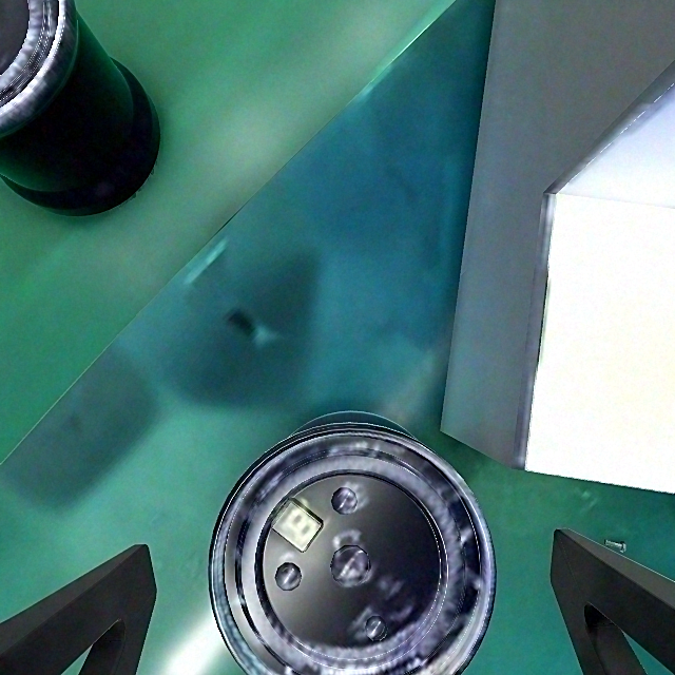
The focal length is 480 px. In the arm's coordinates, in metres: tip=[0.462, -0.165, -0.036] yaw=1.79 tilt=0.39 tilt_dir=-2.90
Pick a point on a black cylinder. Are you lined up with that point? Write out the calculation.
Black cylinder: at (350, 581)
Spot straight below the gripper: (351, 535)
Offset right in the image ~ 0.000 m
Offset up in the image ~ -0.010 m
Image right, in the arm's axes = (cos(yaw), sin(yaw)) = (cos(1.79), sin(1.79)) = (-0.217, 0.976)
Image up, in the arm's axes = (-sin(yaw), cos(yaw)) = (-0.976, -0.217)
Move = offset right * image right + offset up * image up = 0.000 * (-0.217, 0.976) + (-0.010) * (-0.976, -0.217) = (0.010, 0.002) m
Goal = tip + move = (0.462, -0.165) + (0.010, 0.002) = (0.472, -0.163) m
Length of the move = sqrt(0.010**2 + 0.002**2) = 0.010 m
Lined up (within 0.02 m)? 0.010 < 0.02, so yes
